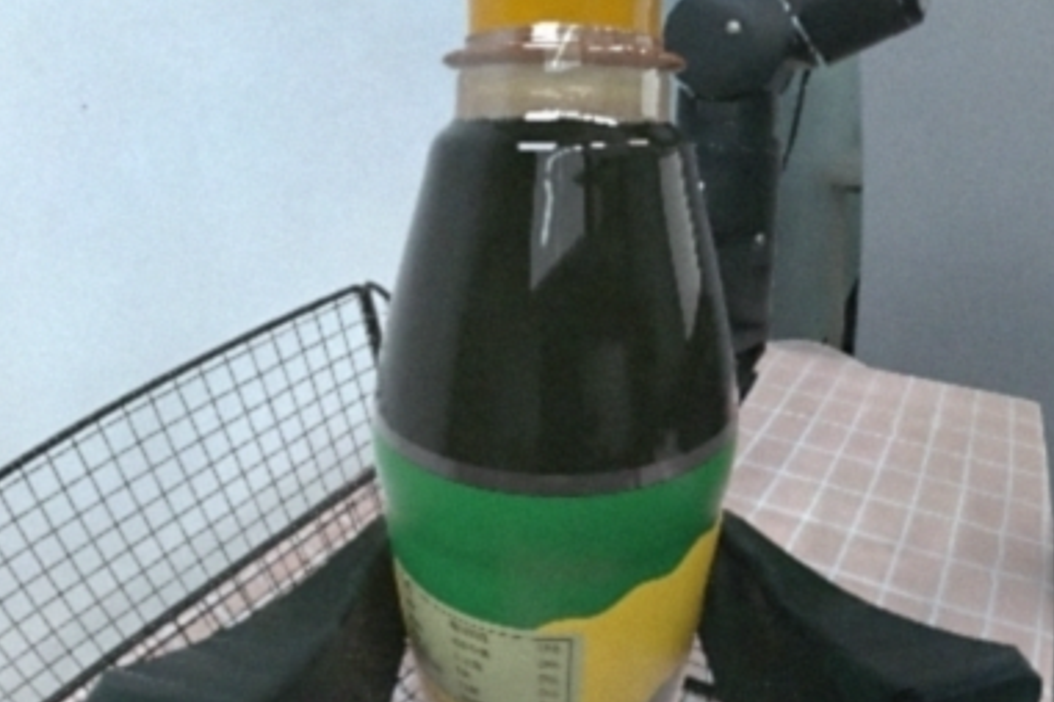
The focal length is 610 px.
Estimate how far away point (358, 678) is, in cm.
8.2
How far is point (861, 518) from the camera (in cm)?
42.8
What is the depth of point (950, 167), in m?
0.723
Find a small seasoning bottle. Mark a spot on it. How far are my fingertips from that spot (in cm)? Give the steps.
Where the fingertips would meet: pixel (550, 557), depth ≈ 11.8 cm
Small seasoning bottle: pixel (574, 192), depth ≈ 6.1 cm
Ahead = object depth - fingertip depth = 6.1 - 11.8 = -5.7 cm
Right of the fingertips ≈ 0.3 cm
Down from the fingertips ≈ -5.2 cm
Distance = √(ahead² + right² + down²) = √((-5.7)² + 0.3² + (-5.2)²) = 7.7 cm
